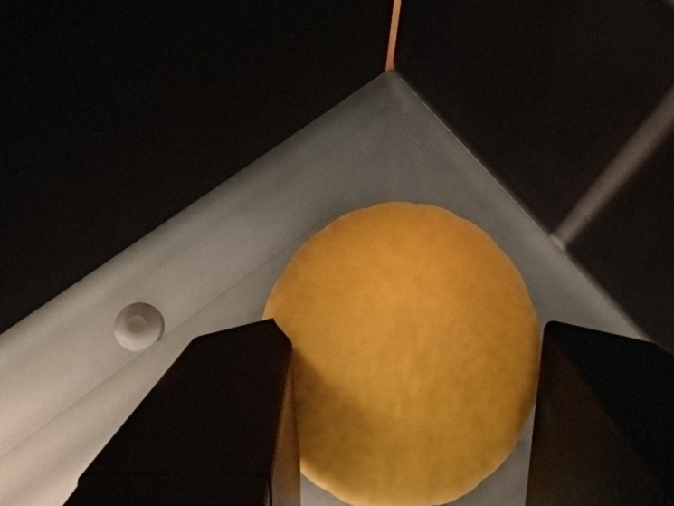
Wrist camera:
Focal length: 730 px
the point at 593,81 distance to camera (cm): 7.8
the point at 664,5 range from camera (cm): 6.4
the yellow egg-shaped toy at 429,344 depth (from camera) (cm): 5.2
the point at 636,216 range from camera (cm): 8.6
nearer of the point at 351,61 and the point at 466,462: point at 466,462
which nearer the point at 185,115 or the point at 294,466: point at 294,466
